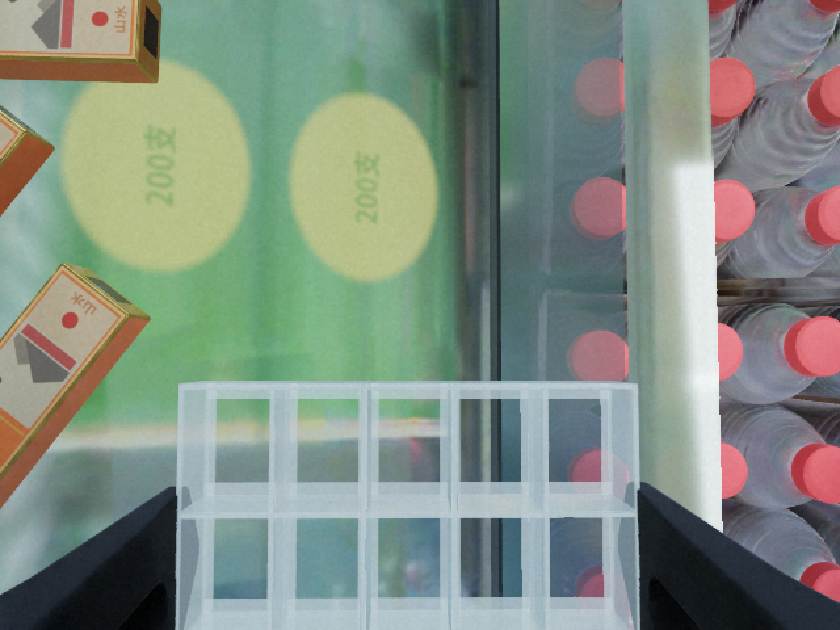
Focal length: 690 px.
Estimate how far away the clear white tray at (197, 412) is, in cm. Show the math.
True size ≈ 7.3 cm
Opposite edges: (177, 505), (637, 505)
Size in pixels = 637 - 177 = 460 px
Distance from the camera = focal length * true size / size in pixels = 690 * 7.3 / 460 = 10.9 cm
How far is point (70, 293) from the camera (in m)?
0.14
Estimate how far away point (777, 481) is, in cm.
39.6
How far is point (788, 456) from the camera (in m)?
0.39
